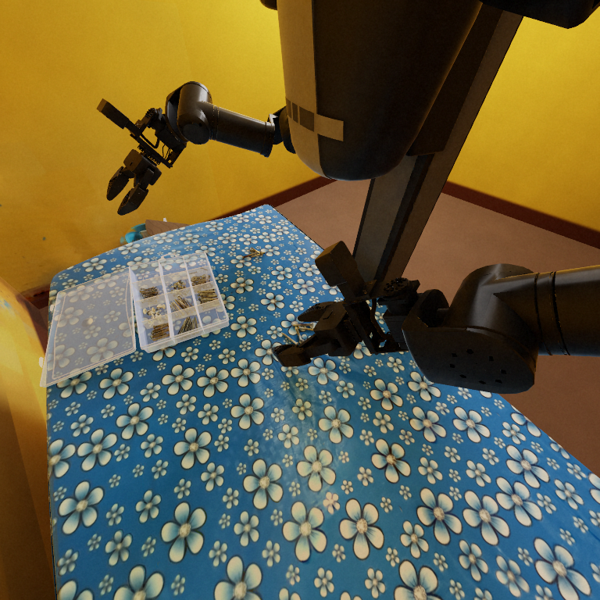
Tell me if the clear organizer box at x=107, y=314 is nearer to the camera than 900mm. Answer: yes
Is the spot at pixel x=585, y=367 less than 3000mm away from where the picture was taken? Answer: yes
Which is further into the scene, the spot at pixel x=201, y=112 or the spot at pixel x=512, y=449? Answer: spot at pixel x=201, y=112
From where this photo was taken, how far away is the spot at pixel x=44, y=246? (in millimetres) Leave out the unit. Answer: 1334
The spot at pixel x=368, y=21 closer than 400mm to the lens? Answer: yes
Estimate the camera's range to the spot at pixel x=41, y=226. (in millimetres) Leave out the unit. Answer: 1279
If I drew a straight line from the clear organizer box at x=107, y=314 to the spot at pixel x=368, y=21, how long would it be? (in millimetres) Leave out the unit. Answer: 679
